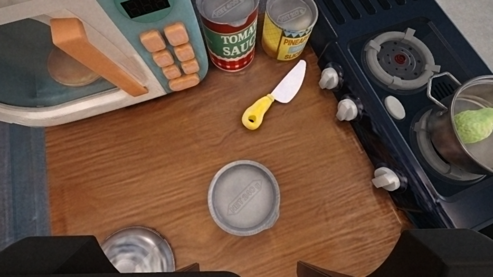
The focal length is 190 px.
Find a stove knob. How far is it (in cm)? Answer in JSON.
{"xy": [346, 108], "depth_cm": 22.4}
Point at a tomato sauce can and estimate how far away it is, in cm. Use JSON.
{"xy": [225, 42], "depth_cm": 21.0}
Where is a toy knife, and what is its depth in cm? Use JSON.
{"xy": [288, 91], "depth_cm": 25.5}
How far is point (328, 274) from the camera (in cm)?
9.3
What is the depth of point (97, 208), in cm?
21.7
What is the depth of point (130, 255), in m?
0.194
